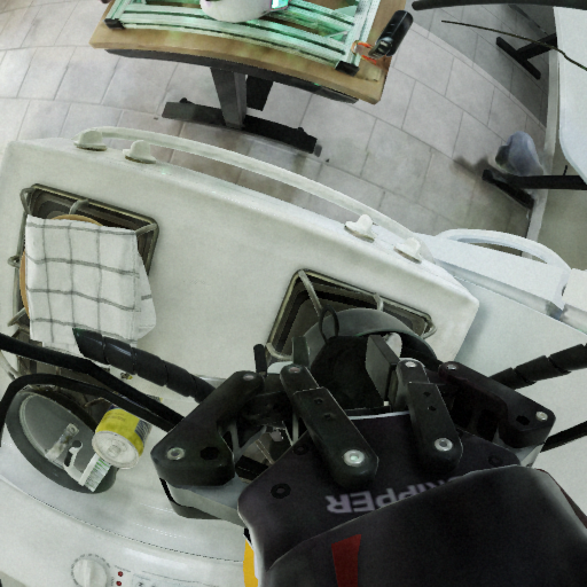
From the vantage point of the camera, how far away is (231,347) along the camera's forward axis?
385mm

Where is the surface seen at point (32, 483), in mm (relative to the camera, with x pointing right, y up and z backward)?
(-482, -351, -326)

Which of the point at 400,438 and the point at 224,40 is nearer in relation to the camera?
the point at 400,438

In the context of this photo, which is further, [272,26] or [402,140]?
[402,140]

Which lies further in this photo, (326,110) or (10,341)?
(326,110)

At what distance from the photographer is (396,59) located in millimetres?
1079

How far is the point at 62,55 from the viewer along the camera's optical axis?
837 millimetres

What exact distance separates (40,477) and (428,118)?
1.831m

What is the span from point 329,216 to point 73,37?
1.628m

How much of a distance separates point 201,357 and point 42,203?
32.1cm

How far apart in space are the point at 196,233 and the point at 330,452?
31.9cm

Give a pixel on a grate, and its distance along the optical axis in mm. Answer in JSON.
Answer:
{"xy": [377, 299], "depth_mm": 365}

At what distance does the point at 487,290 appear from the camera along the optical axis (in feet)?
1.426

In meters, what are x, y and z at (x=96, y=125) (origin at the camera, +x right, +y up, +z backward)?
(-0.875, 0.747, -0.995)

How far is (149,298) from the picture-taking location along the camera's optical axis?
30.1 cm

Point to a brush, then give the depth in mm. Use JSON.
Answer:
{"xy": [91, 480], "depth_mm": 319}

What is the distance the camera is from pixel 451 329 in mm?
419

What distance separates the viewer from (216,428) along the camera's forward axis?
0.083m

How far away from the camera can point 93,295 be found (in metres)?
0.281

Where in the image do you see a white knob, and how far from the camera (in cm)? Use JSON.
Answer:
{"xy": [95, 570], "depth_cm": 23.5}
